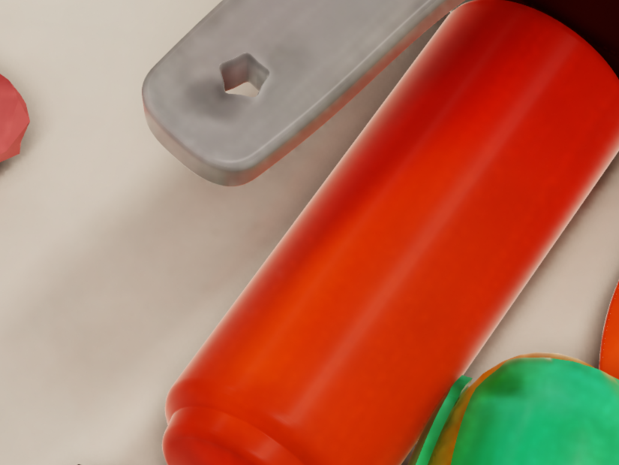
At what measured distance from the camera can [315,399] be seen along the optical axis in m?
0.509

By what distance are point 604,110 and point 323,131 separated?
0.180ft

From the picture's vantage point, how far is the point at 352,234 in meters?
0.524

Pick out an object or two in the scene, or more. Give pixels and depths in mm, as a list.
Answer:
- red squeeze bottle (551, 116): 539 mm

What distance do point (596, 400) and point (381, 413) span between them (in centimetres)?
3.3

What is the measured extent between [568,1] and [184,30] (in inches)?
3.07

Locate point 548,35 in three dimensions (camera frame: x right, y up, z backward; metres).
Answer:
(0.039, 0.032, -0.544)

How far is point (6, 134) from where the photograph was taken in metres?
0.557

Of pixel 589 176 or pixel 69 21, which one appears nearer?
pixel 589 176

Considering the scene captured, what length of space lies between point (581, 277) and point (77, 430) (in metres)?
0.088

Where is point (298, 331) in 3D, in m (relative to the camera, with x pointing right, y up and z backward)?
(-0.002, -0.015, -0.514)

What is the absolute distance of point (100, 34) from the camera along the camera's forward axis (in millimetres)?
584

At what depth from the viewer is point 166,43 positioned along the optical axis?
58.3 cm

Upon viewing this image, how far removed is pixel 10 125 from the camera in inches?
21.94

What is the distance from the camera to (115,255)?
0.564 meters

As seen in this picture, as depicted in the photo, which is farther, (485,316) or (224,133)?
(485,316)

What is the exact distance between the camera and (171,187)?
0.570 m
